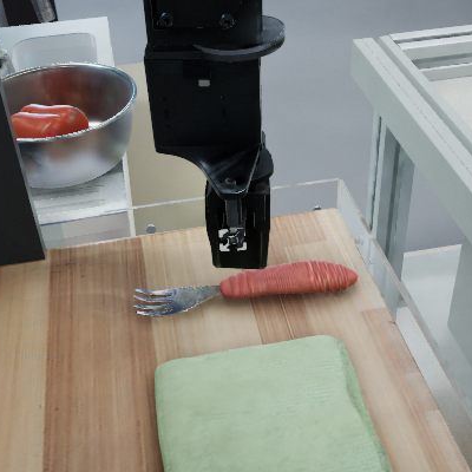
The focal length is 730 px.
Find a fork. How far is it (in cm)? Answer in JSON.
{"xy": [182, 300], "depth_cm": 43.4}
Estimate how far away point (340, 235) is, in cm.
48.2
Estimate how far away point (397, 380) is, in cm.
38.4
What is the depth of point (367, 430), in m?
0.352
